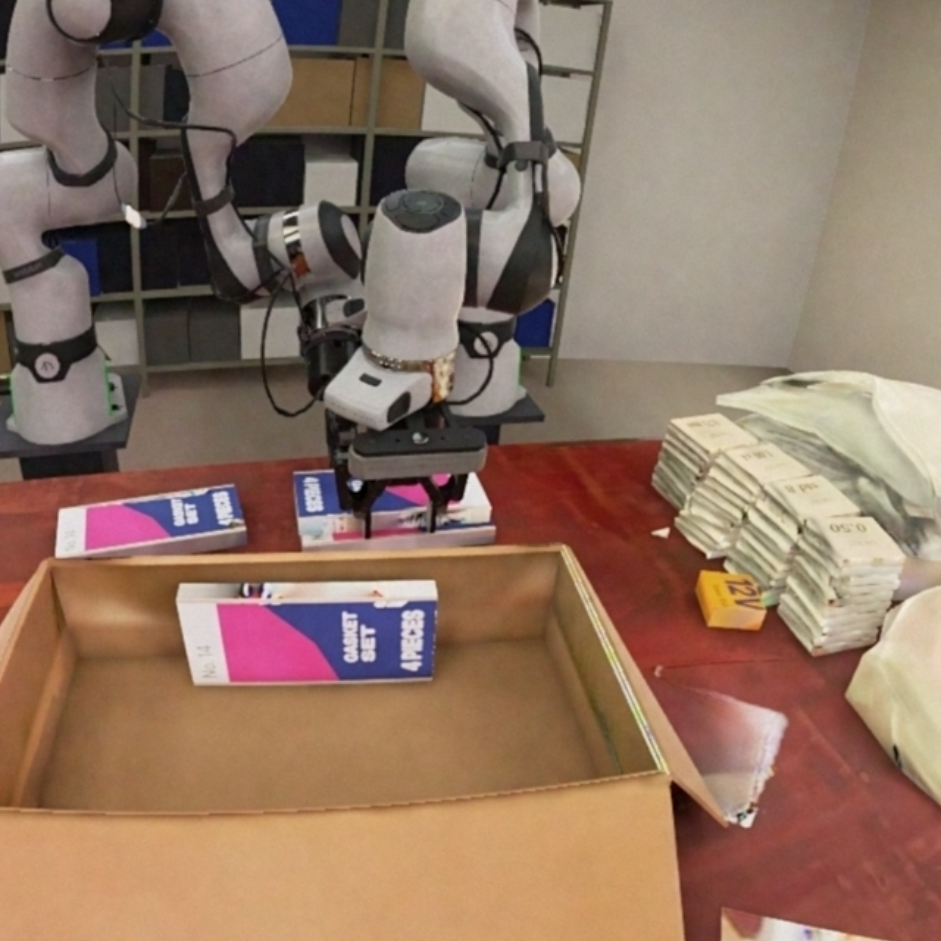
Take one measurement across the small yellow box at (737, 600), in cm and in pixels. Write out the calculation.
Physical size ≈ 7.0 cm
Edges: (698, 597), (762, 603)
Apparent size = √((762 − 698)² + (603 − 597)²) = 64 px
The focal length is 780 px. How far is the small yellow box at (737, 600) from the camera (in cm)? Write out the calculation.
Depth = focal length × physical size / apparent size = 780 × 7.0 / 64 = 85.3 cm
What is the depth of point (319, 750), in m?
0.579
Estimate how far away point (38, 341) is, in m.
0.832
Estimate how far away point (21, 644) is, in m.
0.478
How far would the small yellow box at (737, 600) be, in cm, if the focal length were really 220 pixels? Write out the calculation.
Depth = focal length × physical size / apparent size = 220 × 7.0 / 64 = 24.1 cm
